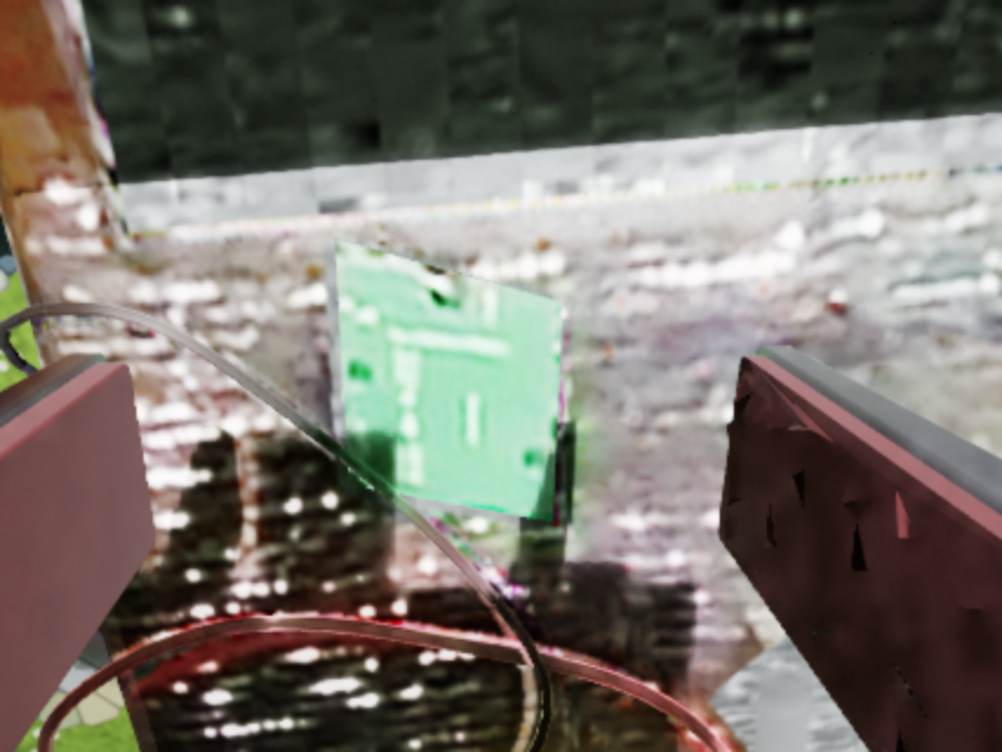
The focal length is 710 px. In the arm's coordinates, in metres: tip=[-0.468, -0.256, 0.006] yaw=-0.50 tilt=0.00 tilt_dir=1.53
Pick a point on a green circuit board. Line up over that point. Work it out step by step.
Green circuit board: pixel (448, 358)
Where the gripper would land: (433, 318)
Error right in the picture: about 0.002 m
Error up in the picture: about -0.008 m
Picture right, in the arm's axes = (cos(yaw), sin(yaw)) = (cos(-0.50), sin(-0.50)) = (0.878, -0.479)
Picture up, in the arm's axes = (-sin(yaw), cos(yaw)) = (0.479, 0.878)
Move = error right * picture right + error up * picture up = 0.002 * (0.878, -0.479) + (-0.008) * (0.479, 0.878) = (-0.002, -0.008) m
Target = tip + move = (-0.468, -0.256) + (-0.002, -0.008) = (-0.470, -0.264) m
Distance to move = sqrt((-0.002)^2 + (-0.008)^2) = 0.008 m
Lined up to begin with (within 0.02 m)? 0.008 < 0.02, so yes
